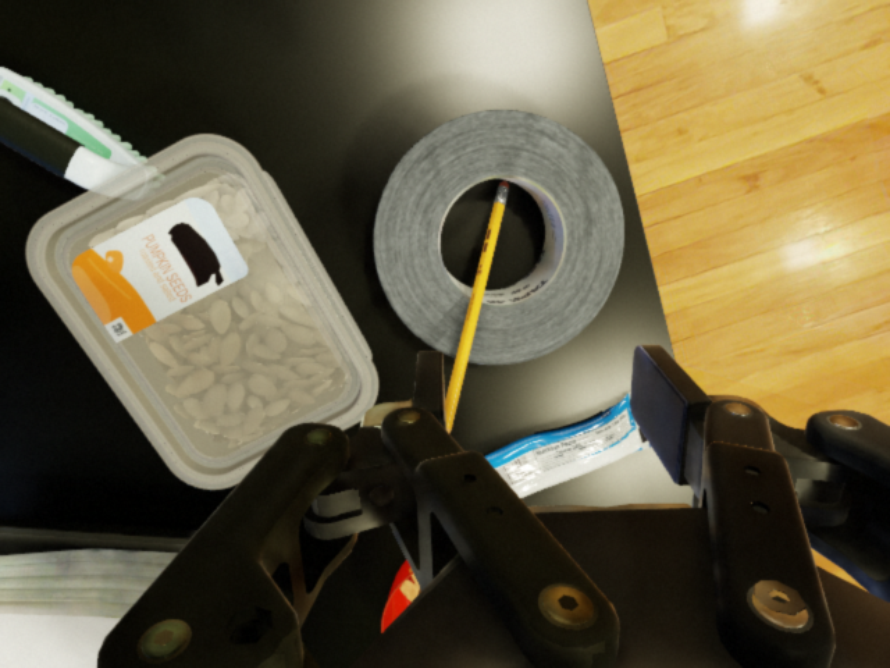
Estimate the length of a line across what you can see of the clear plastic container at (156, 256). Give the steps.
True size ≈ 14.6 cm
Edge pixels: (101, 375), (315, 253)
Apparent size = √((315 - 101)² + (375 - 253)²) = 246 px
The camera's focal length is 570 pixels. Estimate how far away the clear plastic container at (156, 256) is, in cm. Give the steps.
Distance = focal length × true size / apparent size = 570 × 14.6 / 246 = 33.8 cm
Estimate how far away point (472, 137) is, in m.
0.334
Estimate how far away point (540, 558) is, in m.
0.075
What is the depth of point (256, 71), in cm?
36.1
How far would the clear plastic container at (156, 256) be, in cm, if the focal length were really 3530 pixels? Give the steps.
Distance = focal length × true size / apparent size = 3530 × 14.6 / 246 = 209.5 cm
